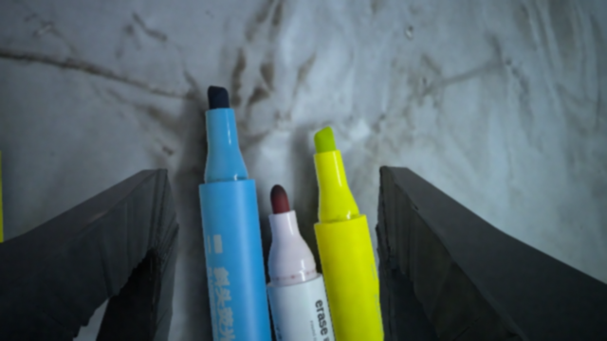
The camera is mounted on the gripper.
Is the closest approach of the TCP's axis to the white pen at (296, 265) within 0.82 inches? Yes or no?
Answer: No
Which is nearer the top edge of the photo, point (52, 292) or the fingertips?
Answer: The fingertips
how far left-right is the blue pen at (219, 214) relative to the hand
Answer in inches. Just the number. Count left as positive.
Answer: 0.7
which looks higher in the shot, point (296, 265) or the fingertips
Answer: The fingertips
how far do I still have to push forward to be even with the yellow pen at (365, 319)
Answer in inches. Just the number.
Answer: 1.2
